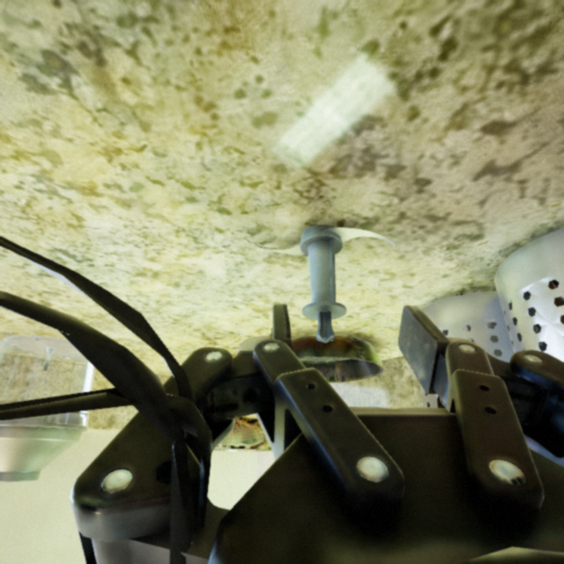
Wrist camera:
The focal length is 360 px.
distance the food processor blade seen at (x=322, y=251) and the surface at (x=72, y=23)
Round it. 0.16 m
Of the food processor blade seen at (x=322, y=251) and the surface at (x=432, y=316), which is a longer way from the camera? The surface at (x=432, y=316)
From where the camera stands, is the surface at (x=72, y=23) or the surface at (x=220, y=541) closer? The surface at (x=220, y=541)
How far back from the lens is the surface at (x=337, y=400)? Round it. 0.09 m
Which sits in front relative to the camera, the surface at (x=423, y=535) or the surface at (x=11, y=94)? The surface at (x=423, y=535)
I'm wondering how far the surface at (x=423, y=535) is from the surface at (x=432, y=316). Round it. 0.30 m
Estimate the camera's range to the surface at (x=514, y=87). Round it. 0.15 m
